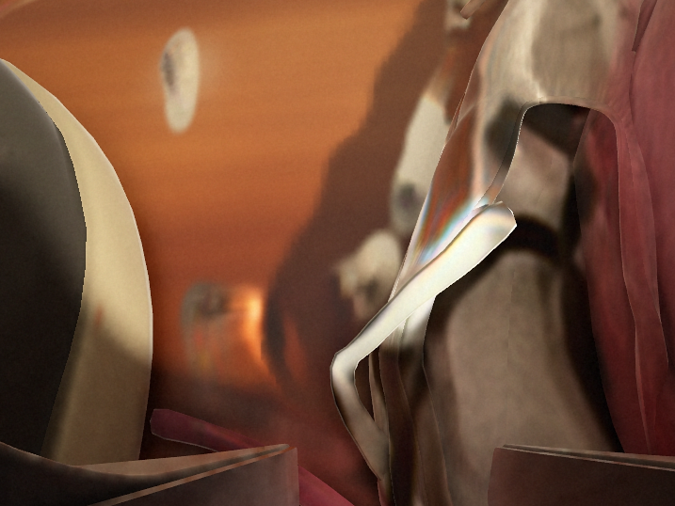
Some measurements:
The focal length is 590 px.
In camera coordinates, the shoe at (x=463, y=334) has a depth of 136 millimeters.
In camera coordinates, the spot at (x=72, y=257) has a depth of 132 millimeters.
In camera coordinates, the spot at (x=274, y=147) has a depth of 191 millimeters.
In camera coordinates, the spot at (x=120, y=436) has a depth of 130 millimeters.
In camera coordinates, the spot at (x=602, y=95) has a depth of 136 millimeters.
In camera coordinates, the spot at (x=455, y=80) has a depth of 200 millimeters.
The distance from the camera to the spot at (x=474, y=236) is 114 millimeters.
